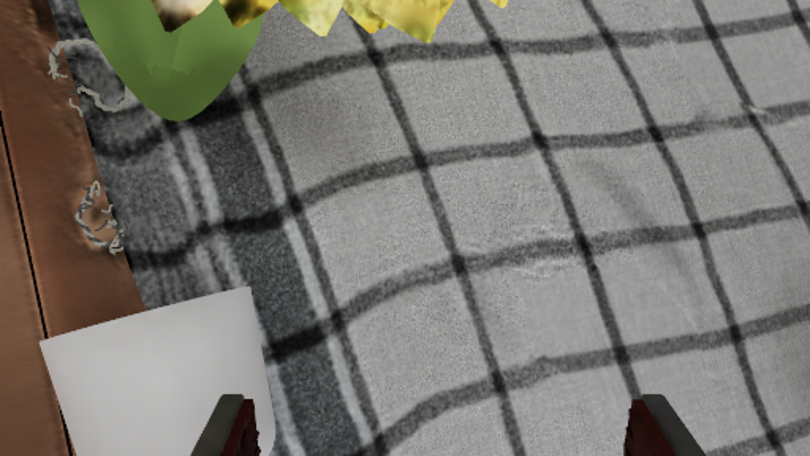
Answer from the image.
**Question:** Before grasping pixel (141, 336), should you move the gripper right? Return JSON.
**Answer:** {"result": false}

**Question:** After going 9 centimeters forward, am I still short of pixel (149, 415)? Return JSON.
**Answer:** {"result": false}

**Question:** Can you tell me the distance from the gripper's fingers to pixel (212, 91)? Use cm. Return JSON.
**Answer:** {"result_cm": 12.2}

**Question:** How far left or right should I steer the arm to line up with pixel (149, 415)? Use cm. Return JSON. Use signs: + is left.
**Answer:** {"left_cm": 8.8}

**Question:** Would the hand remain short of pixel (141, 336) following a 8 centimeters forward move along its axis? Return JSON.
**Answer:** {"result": false}

